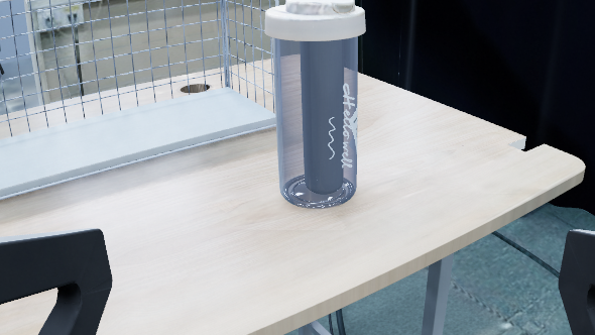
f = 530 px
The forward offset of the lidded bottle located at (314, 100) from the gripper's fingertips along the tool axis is 31.4cm.
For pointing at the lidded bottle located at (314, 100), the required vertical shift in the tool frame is down.
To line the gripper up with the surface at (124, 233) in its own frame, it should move 18.8cm left and 14.2cm down.
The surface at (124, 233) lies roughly 36.9cm from the fingertips.
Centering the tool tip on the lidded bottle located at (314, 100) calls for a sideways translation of 2.4cm left.
